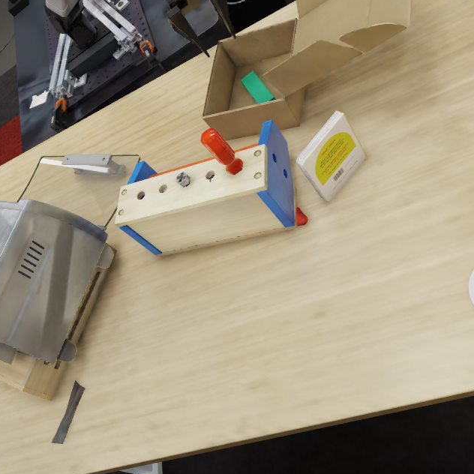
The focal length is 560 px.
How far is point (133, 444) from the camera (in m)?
0.792
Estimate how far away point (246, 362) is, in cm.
75.6
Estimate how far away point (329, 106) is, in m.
0.885
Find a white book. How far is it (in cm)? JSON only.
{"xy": [316, 160], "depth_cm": 74.4}
